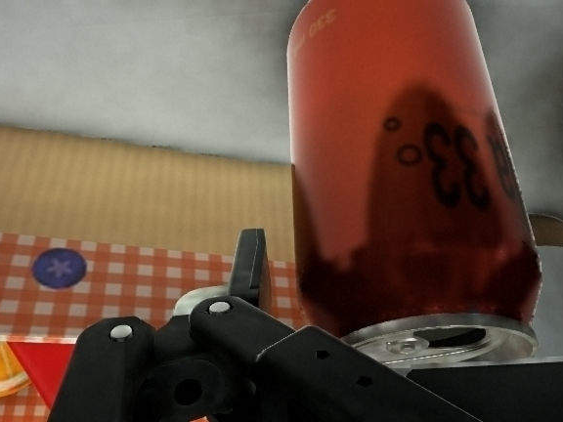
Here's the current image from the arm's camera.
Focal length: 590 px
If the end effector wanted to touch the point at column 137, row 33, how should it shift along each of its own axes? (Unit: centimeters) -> left 9.2, then up 4.8, then forward 6.3
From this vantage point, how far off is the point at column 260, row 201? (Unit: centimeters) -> 26.0
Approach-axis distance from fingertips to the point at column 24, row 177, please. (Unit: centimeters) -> 6.2
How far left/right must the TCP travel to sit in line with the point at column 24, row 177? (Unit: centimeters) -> left 14.2
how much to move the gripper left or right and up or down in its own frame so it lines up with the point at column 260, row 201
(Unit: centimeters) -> left 5.1, then down 2.5
